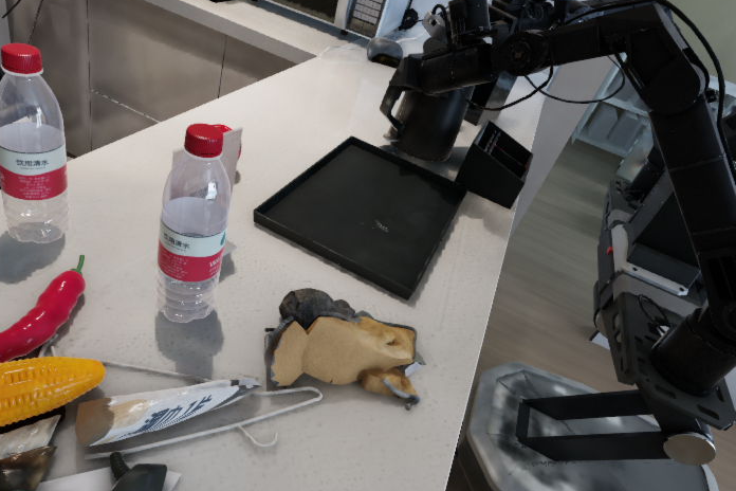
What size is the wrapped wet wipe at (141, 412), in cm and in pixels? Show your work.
Real size: about 14.7 cm
Edge pixels: (75, 426), (257, 389)
Apparent size = sqrt((257 - 75)^2 + (426 - 389)^2) = 186 px
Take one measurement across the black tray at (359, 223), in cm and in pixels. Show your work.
Real size: about 24.2 cm
Edge pixels: (300, 174), (439, 245)
Apparent size = sqrt((439 - 300)^2 + (245 - 174)^2) = 156 px
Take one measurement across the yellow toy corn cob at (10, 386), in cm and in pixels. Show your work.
Real size: about 4.6 cm
Edge pixels: (4, 361), (20, 420)
Apparent size = sqrt((20 - 4)^2 + (420 - 361)^2) = 61 px
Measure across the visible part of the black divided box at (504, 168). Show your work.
Real size: about 11.6 cm
Edge pixels: (468, 150), (526, 179)
Apparent size = sqrt((526 - 468)^2 + (179 - 150)^2) = 65 px
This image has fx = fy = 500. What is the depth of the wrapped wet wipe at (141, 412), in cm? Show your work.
Depth = focal length * real size / apparent size = 500 * 14.7 / 186 = 39.5 cm
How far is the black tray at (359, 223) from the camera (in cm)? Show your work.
Depth = focal length * real size / apparent size = 500 * 24.2 / 156 = 77.6 cm
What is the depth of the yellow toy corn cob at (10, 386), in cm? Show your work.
Depth = focal length * real size / apparent size = 500 * 4.6 / 61 = 37.7 cm
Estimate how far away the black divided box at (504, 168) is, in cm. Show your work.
Depth = focal length * real size / apparent size = 500 * 11.6 / 65 = 89.2 cm
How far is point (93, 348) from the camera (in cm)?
46.5
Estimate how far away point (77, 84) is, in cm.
176.7
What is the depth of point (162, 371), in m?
0.46
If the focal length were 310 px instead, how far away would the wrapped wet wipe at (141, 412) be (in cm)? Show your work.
Depth = focal length * real size / apparent size = 310 * 14.7 / 186 = 24.5 cm
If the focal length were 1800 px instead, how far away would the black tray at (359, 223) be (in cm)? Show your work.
Depth = focal length * real size / apparent size = 1800 * 24.2 / 156 = 279.2 cm
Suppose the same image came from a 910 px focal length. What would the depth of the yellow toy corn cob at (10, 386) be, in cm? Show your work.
Depth = focal length * real size / apparent size = 910 * 4.6 / 61 = 68.6 cm
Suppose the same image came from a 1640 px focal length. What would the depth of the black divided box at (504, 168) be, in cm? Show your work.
Depth = focal length * real size / apparent size = 1640 * 11.6 / 65 = 292.7 cm
